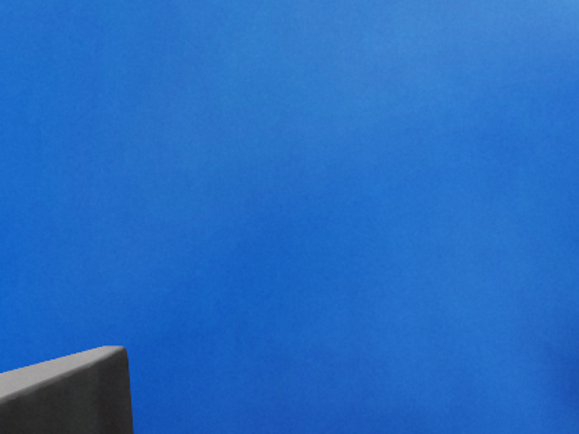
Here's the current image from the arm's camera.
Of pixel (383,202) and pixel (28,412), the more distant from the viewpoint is pixel (383,202).
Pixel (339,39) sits twenty-four centimetres from the camera.
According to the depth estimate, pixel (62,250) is twenty-three centimetres from the camera.
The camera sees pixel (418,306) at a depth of twenty-two centimetres.
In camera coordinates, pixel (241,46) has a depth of twenty-four centimetres.
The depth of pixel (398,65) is twenty-four centimetres.
